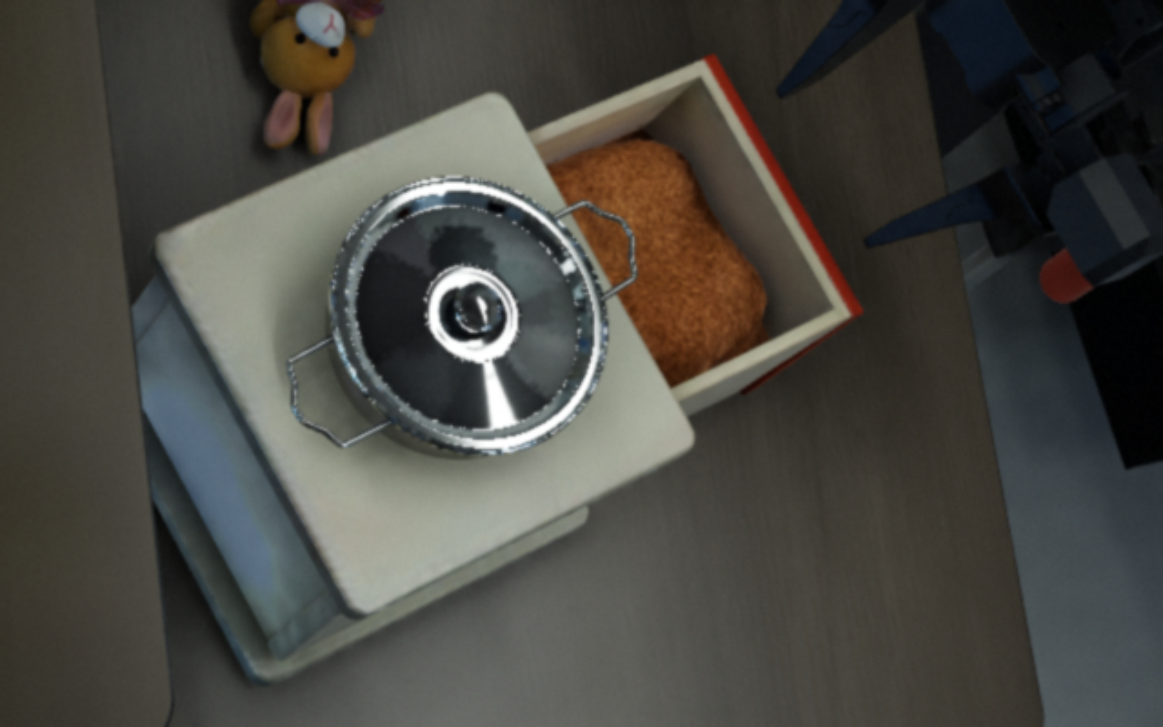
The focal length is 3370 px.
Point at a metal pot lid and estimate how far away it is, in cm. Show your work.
Location: (429, 268)
Endpoints: (468, 180), (468, 452)
Span in pixels = 452 - 180 = 272 px
Physical span ≈ 9.8 cm
Depth = focal length × physical span / span in pixels = 3370 × 9.8 / 272 = 121.4 cm
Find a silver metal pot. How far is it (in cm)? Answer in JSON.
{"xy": [340, 364], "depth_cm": 114.3}
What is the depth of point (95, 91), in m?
1.14
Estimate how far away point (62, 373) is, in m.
1.10
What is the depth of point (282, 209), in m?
1.17
